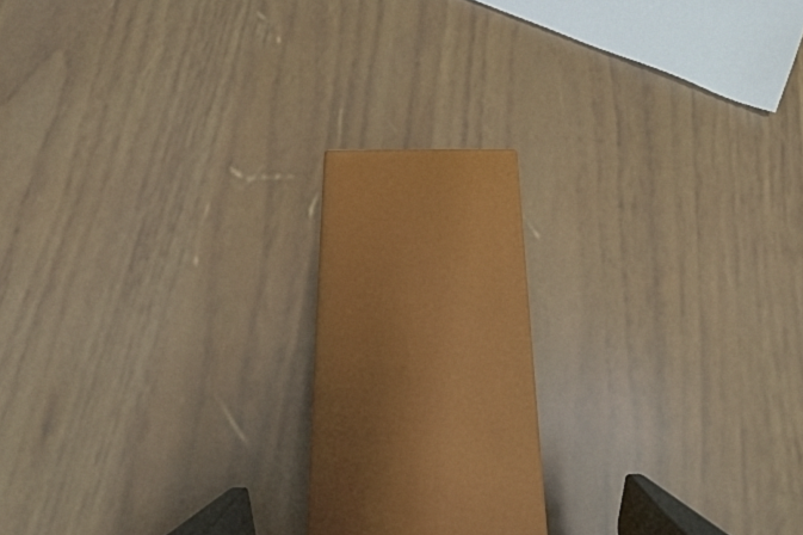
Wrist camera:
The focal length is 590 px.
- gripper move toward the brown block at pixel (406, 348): 0.5 cm to the left, 3.1 cm up, 0.5 cm forward
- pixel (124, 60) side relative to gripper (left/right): Left
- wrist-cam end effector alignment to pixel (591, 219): 4.5 cm to the right, 3.1 cm up
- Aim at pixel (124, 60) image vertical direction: Up
